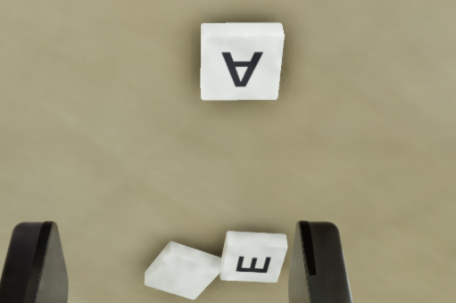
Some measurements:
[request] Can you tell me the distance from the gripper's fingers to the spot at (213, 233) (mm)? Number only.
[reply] 78
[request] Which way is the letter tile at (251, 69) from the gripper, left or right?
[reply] right
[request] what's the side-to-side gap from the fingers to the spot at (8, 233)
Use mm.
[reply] 57 to the left
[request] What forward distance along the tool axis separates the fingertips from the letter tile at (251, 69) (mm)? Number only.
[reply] 46
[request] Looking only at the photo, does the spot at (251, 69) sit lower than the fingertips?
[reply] no
